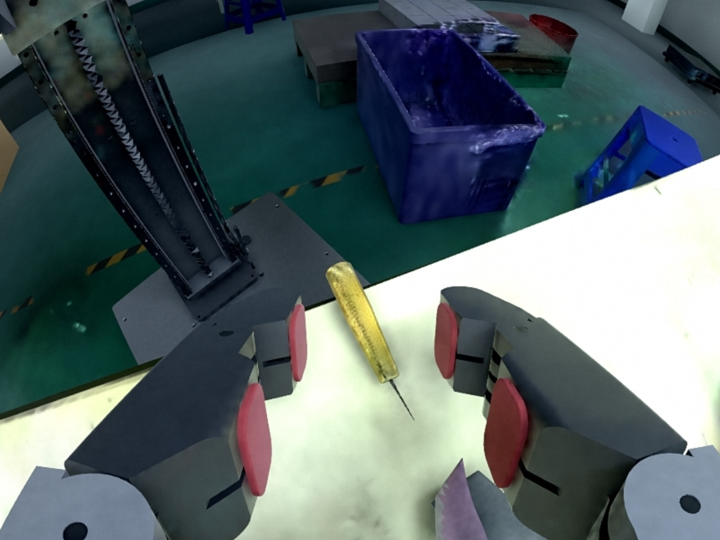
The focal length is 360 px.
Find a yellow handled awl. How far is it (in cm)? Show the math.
Position in the image: (336, 277)
Edges: (335, 264), (401, 400)
Size in the image = sqrt((401 - 335)**2 + (400 - 264)**2) = 151 px
Physical size ~ 9.2 cm
Distance = focal length * physical size / size in the image = 360 * 9.2 / 151 = 21.9 cm
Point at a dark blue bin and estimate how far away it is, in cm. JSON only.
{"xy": [487, 139], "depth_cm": 104.9}
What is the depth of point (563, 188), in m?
1.49
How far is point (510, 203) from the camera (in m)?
1.43
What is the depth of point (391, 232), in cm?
135.0
